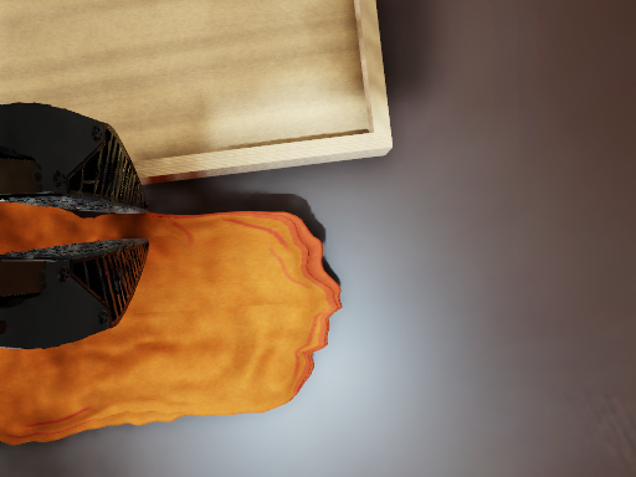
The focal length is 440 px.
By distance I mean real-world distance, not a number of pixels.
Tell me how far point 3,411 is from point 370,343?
20.1cm

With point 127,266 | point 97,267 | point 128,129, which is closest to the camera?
point 97,267

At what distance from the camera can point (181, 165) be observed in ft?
0.707

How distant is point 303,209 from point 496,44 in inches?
5.36

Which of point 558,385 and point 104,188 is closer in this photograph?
point 104,188

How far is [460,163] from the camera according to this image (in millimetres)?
240

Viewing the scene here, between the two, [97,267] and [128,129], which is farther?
[128,129]

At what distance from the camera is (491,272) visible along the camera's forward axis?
0.791ft

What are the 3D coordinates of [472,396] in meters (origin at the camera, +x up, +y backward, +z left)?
(-0.087, -0.243, -0.085)

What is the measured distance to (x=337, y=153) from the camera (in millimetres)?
215

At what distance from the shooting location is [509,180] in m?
0.240

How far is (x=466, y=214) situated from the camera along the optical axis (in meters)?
0.240

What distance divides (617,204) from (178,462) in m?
0.279

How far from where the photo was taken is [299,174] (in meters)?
0.240

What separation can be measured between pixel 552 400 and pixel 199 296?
0.199 meters

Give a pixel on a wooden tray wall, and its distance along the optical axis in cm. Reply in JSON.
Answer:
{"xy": [347, 143], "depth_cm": 21.5}

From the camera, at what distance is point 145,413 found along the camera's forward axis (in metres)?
0.240

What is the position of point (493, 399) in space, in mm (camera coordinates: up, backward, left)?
(-88, -243, -96)
